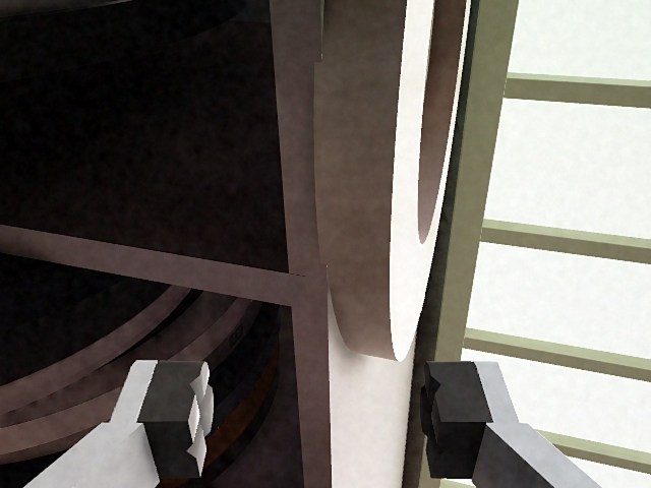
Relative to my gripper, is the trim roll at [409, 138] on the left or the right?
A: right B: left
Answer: A: right
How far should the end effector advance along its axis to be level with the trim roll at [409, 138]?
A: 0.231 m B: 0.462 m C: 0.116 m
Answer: C: 0.116 m
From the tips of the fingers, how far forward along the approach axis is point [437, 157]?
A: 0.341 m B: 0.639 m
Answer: A: 0.341 m
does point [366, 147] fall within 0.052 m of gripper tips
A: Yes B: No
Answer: B: No
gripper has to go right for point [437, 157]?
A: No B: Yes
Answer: B: Yes
